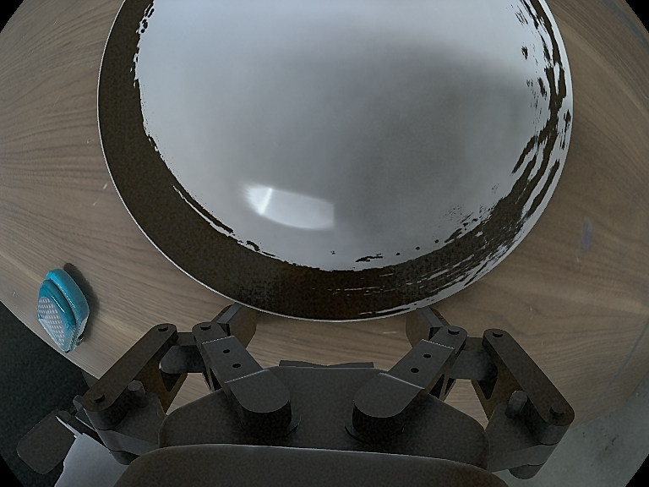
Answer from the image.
Q: What's the depth to the surface at <364, 29> in cm? Digits only.
A: 9.5
Q: For the surface at <282, 229> and the surface at <383, 482>, how much farther from the camera is the first in cm? Digits only.
A: 11.1
Q: From this vantage point, how far off is the surface at <195, 117> in cm? Digits only.
A: 11.2
